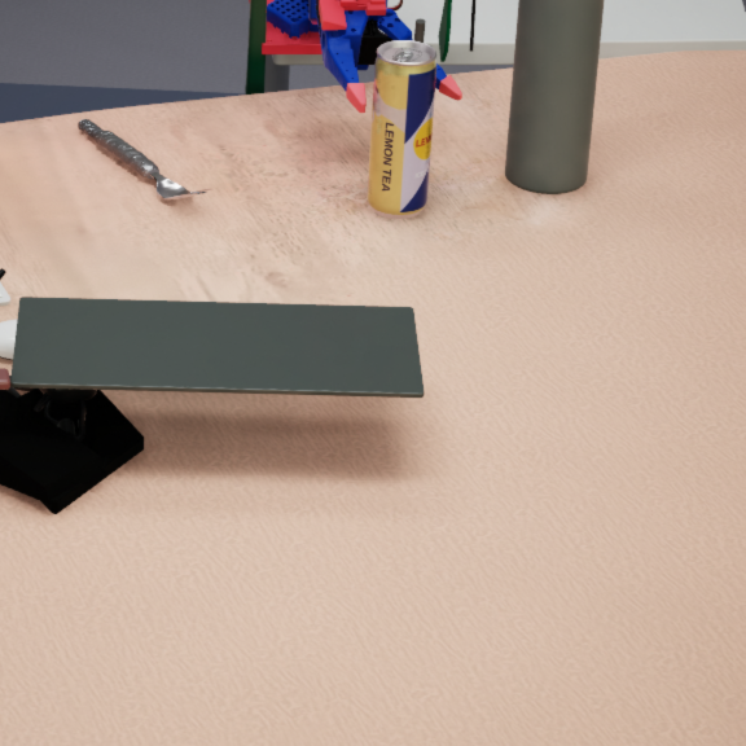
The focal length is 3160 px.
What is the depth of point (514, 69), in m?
2.742
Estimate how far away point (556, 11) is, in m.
2.684
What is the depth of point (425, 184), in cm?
270.5
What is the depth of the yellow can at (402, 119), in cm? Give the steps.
Real size ≈ 15.2 cm
Opposite edges: (396, 218), (407, 40)
Apparent size = sqrt((407 - 396)^2 + (218 - 40)^2) = 178 px
Depth = focal length * real size / apparent size = 3160 * 15.2 / 178 = 269.8 cm
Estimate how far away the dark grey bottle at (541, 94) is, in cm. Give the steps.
Real size ≈ 7.2 cm
Opposite edges: (511, 92), (594, 98)
Apparent size = sqrt((594 - 511)^2 + (98 - 92)^2) = 83 px
Depth = focal length * real size / apparent size = 3160 * 7.2 / 83 = 274.1 cm
